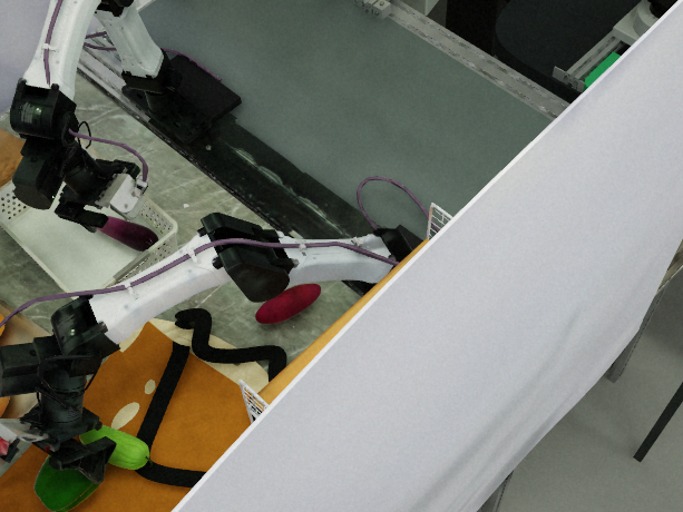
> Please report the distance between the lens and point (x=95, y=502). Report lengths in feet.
Maybe 4.4ft.
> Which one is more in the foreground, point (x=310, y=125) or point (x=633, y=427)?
Point (x=310, y=125), it seems.
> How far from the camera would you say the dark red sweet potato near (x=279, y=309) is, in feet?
Looks like 4.8ft.
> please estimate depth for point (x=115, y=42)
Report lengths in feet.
About 5.0ft.
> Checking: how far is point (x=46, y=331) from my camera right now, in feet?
Point (x=46, y=331) sits about 5.0ft away.
